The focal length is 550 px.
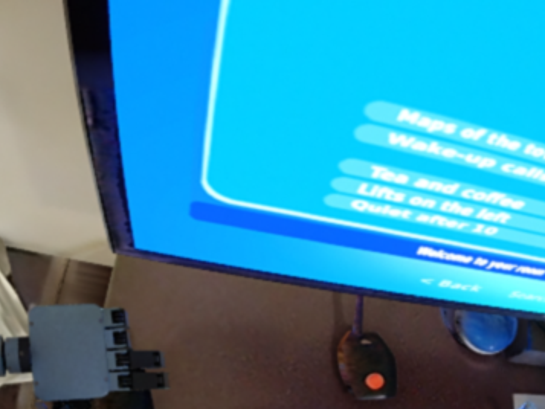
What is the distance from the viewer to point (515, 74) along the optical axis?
29.0 cm

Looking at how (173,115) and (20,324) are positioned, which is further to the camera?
(20,324)

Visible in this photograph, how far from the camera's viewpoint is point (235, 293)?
2.743 ft

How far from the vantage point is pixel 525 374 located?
2.721ft

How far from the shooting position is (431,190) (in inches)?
15.82

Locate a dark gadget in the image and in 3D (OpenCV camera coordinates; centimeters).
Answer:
(357,351), at (12.3, 21.6, 77.6)

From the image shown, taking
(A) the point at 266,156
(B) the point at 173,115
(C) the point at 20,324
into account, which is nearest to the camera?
(B) the point at 173,115

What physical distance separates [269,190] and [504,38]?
220mm

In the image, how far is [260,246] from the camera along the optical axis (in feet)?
1.69

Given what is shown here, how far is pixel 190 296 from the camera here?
0.82m

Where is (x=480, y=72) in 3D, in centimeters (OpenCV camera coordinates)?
(11.8, -7.8, 29.5)

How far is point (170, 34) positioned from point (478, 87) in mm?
184

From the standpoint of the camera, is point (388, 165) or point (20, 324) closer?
point (388, 165)

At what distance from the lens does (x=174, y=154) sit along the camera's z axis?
407 mm

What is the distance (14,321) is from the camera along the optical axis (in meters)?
0.82

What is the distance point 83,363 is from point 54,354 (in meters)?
0.04

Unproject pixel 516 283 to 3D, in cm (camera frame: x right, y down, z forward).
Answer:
(25.0, 8.1, 52.0)

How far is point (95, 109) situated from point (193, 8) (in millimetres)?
119
